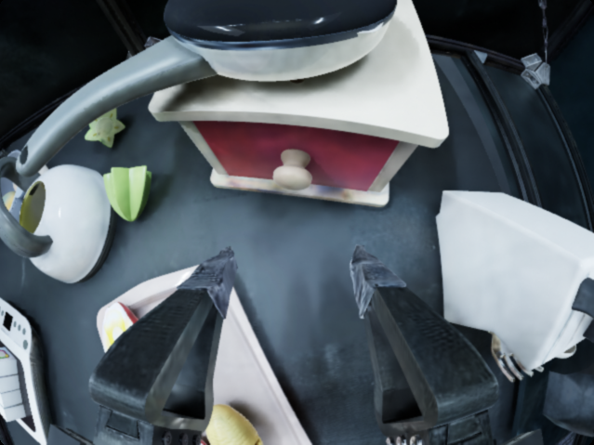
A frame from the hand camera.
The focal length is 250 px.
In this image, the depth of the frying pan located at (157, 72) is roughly 0.08 m.
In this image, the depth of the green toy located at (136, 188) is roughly 0.19 m.
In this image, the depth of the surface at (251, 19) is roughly 0.07 m.
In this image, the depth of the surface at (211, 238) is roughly 0.20 m.
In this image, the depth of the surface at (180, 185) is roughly 0.21 m.
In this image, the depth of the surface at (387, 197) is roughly 0.20 m.
